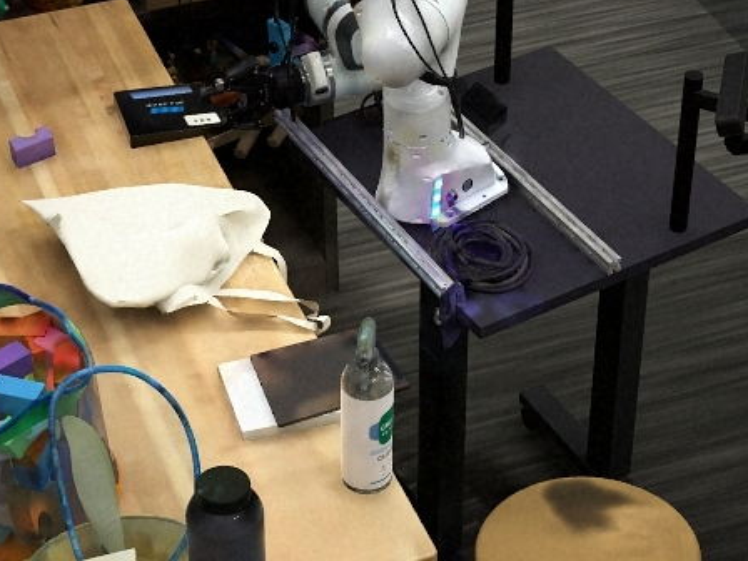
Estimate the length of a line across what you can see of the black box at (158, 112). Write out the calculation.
True span ≈ 16.4 cm
Opposite edges: (120, 120), (213, 103)
Span in pixels = √((213 − 120)² + (120 − 103)²) = 95 px
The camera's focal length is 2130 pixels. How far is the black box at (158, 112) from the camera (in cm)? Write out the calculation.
Distance = focal length × true span / span in pixels = 2130 × 16.4 / 95 = 367.7 cm
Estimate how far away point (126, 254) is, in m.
3.131
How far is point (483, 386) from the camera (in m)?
4.589
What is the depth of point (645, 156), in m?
3.658
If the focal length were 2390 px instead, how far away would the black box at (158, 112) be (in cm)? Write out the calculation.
Distance = focal length × true span / span in pixels = 2390 × 16.4 / 95 = 412.6 cm
